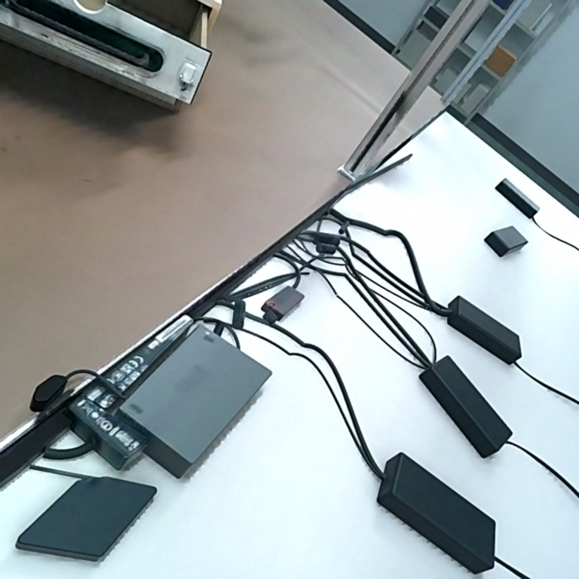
[request] what is distance of pixel 189,44 to the camera
[reply] 66.0 centimetres
[request] Along the viewing direction, how far away is the power supply at 425,500?
[reply] 60.7 centimetres
[request] Between the power supply at 425,500 and the dock at 206,379, what's the distance?
[reply] 31.3 centimetres
[request] Between pixel 126,462 and the flat dark box at 65,530, what's the distance?
[reply] 7.6 centimetres
[request] Depth of the dock at 206,379 from the viewer?
[reply] 55.4 centimetres
